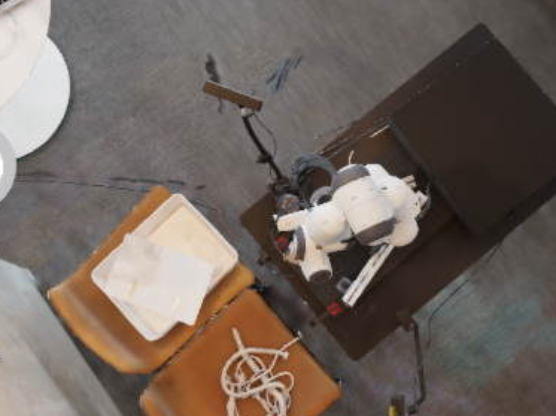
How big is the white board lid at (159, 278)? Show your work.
True size ≈ 29.5 cm
Opposite edges: (115, 262), (203, 295)
Apparent size = √((203 − 115)² + (295 − 262)²) = 94 px
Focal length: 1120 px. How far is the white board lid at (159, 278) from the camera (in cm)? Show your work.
Depth = focal length × true size / apparent size = 1120 × 29.5 / 94 = 351.5 cm
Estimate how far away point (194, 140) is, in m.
4.434
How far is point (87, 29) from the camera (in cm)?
452.1
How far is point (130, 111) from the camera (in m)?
4.456
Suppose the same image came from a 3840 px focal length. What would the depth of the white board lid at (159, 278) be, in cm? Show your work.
Depth = focal length × true size / apparent size = 3840 × 29.5 / 94 = 1205.1 cm
